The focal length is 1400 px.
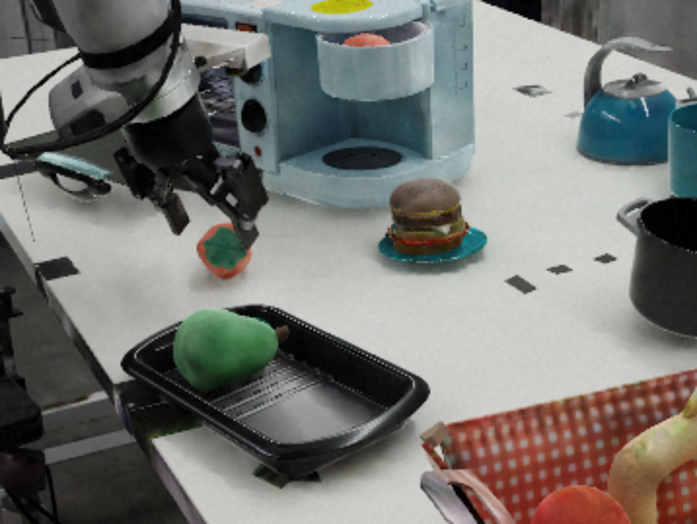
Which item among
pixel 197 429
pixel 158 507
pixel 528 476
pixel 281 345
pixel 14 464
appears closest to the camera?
pixel 528 476

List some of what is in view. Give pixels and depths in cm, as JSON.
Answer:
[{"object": "red strawberry plush", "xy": [220, 252], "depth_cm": 130.7}, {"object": "teal kettle", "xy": [647, 121], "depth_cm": 153.5}]

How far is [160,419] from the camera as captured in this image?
1082mm

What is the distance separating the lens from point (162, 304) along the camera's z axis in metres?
1.279

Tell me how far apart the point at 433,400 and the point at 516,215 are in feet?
1.293

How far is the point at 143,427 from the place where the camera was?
3.520ft

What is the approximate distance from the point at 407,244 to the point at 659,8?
3.953 ft

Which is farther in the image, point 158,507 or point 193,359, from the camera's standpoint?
point 158,507

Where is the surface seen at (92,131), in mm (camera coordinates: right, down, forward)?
(-209, -106, 1146)

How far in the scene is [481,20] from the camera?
219.9 centimetres

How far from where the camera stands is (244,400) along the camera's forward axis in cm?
109.7

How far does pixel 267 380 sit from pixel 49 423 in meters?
1.220

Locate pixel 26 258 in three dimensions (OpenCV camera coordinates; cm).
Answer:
(-32.6, -0.4, 142.3)

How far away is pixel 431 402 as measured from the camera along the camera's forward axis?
3.559 feet

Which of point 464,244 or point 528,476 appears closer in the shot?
point 528,476

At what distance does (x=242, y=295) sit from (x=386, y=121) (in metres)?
0.341

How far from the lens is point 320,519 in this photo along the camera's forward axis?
0.945 metres

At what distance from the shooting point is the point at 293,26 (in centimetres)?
141.3
